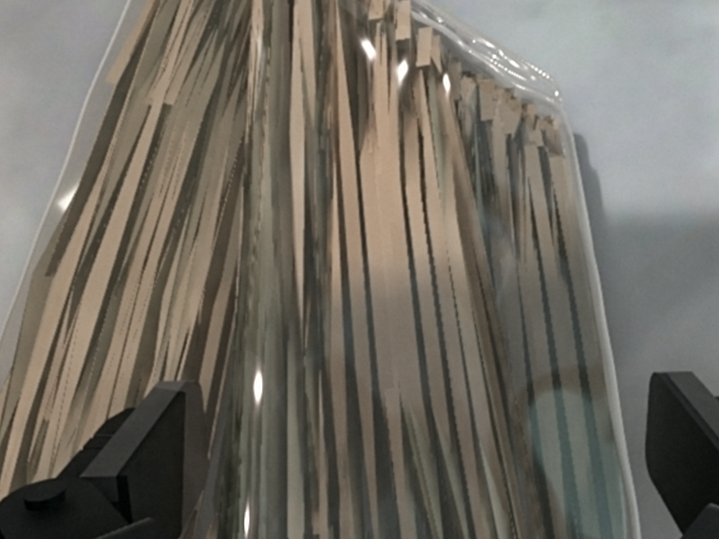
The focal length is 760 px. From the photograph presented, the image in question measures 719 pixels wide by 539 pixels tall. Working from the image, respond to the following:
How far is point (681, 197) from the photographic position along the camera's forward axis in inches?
6.77

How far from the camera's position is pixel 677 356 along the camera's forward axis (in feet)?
0.57

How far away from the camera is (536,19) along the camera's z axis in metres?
0.17

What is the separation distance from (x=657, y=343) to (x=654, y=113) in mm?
55

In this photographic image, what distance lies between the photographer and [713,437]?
0.11 m

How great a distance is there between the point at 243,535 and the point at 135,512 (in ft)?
0.07

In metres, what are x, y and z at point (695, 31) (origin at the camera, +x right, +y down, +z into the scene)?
(0.079, -0.056, 0.170)

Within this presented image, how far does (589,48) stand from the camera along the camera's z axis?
0.17 m

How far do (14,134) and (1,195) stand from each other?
14 mm

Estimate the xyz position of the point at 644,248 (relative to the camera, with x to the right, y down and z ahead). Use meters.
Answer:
(0.068, -0.005, 0.173)

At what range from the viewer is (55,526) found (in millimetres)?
98

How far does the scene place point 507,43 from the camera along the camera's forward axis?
173mm

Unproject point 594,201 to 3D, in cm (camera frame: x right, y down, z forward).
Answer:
(5.6, -1.6, 17.4)

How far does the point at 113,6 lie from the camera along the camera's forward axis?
180mm

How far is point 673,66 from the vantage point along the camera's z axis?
0.17 m
